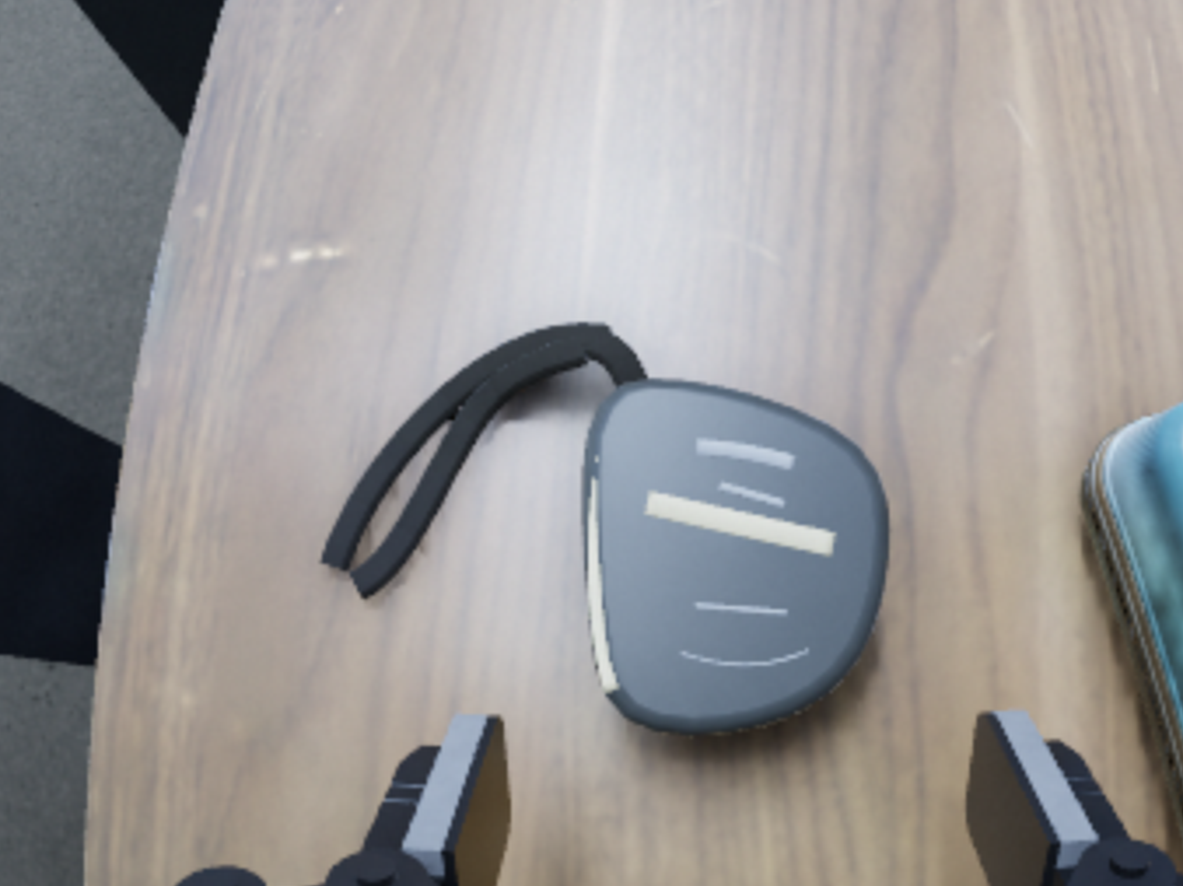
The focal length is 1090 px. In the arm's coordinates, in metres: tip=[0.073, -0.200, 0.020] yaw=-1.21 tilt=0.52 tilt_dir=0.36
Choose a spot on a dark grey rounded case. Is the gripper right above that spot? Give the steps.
Dark grey rounded case: at (789, 548)
Spot straight below the gripper: (727, 749)
Error right in the image ≈ 0.011 m
Error up in the image ≈ 0.038 m
Image right, in the arm's axes = (cos(yaw), sin(yaw)) = (cos(-1.21), sin(-1.21)) = (0.353, -0.936)
Image up, in the arm's axes = (-sin(yaw), cos(yaw)) = (0.936, 0.353)
Move = error right * image right + error up * image up = 0.011 * (0.353, -0.936) + 0.038 * (0.936, 0.353) = (0.039, 0.003) m
Target = tip + move = (0.073, -0.200) + (0.039, 0.003) = (0.112, -0.197) m
Distance to move = sqrt(0.039^2 + 0.003^2) = 0.039 m
Lined up (within 0.02 m)? 0.039 >= 0.02, so no
